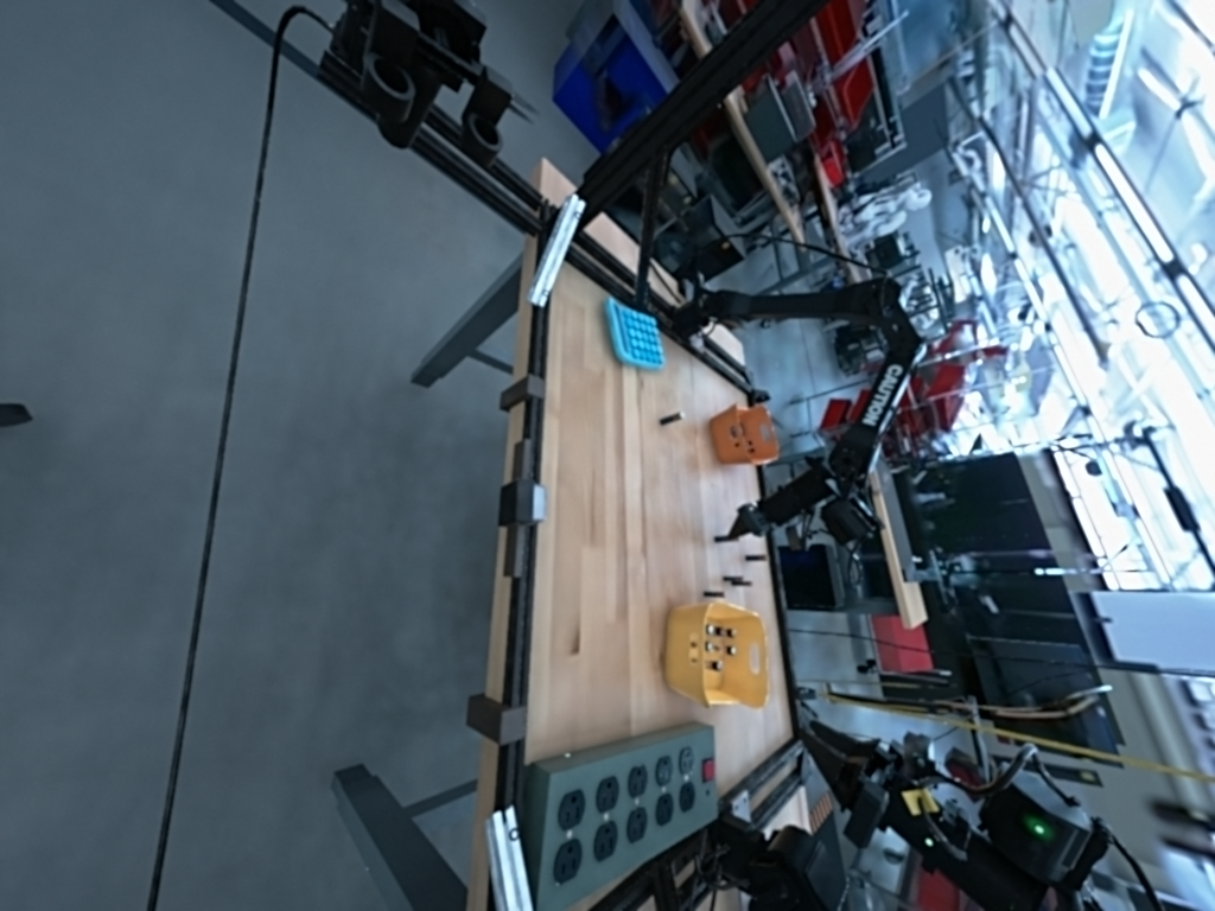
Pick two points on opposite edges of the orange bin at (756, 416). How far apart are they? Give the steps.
Physical size ≈ 13.7 cm
Edges: (735, 403), (750, 463)
Size in pixels = sqrt((750 - 735)^2 + (463 - 403)^2) = 62 px
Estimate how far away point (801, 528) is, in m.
0.62
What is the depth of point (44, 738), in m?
0.63
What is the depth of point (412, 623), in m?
1.06
